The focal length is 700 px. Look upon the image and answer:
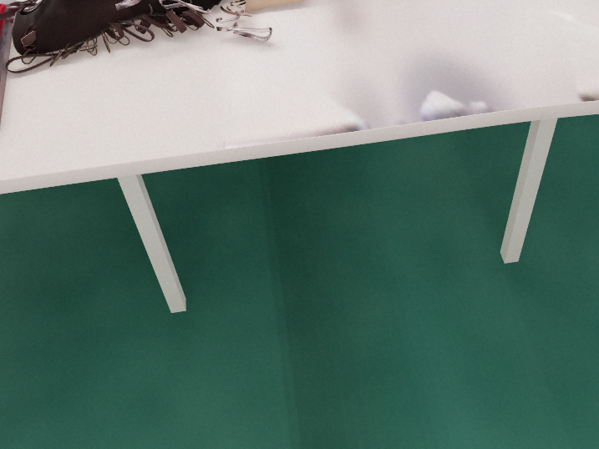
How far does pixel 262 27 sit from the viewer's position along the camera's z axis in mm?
1618

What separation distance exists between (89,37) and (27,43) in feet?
0.45

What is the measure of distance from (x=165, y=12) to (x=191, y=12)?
0.06 meters

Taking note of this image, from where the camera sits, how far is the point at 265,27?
5.304ft

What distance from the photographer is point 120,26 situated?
166.6 cm

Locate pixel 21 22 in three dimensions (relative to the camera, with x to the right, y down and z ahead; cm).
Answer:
(-65.4, -47.6, 166.0)

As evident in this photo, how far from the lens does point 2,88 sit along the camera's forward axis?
5.219 feet

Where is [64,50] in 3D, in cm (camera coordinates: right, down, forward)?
(-54.7, -40.7, 164.5)

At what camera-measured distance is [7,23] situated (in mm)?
1732

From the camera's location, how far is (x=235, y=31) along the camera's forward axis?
1660mm

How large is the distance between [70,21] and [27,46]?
124 mm

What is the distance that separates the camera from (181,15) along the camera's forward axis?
1670 millimetres

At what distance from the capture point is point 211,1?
1734 mm

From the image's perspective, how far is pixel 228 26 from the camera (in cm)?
164.6

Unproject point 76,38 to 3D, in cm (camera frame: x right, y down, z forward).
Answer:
(-51.7, -43.2, 163.3)
